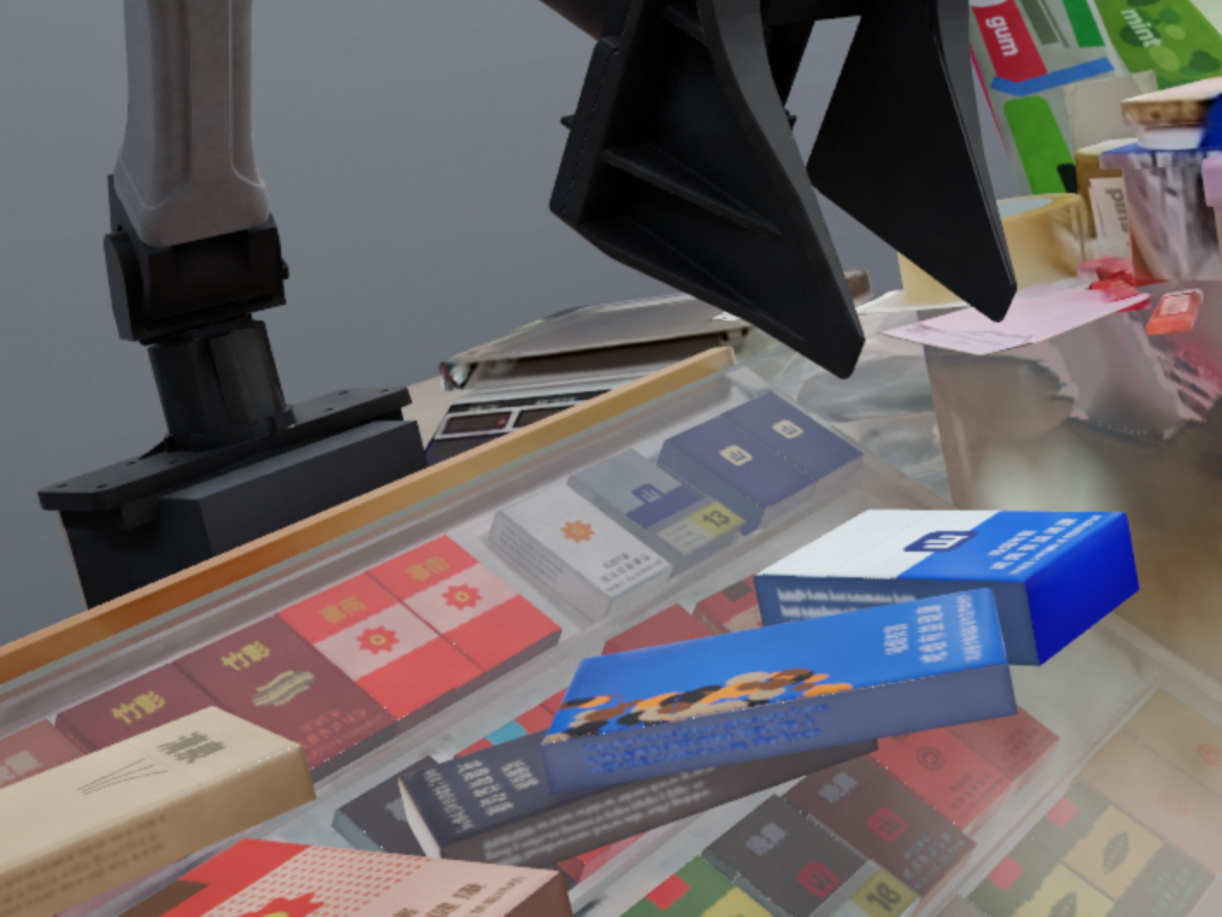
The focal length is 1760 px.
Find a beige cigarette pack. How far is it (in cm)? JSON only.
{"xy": [181, 767], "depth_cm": 42.8}
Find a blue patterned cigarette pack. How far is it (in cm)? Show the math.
Pixel: (967, 679)
Opposite edges: (548, 729), (1004, 650)
Span in pixels = √((1004 − 548)² + (729 − 650)²) = 463 px
Actual span ≈ 9.9 cm
Depth = focal length × actual span / span in pixels = 1760 × 9.9 / 463 = 37.6 cm
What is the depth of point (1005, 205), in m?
1.06
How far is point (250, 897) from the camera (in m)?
0.33
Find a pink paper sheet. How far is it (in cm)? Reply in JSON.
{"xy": [1024, 321], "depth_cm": 88.0}
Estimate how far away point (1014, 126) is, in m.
1.12
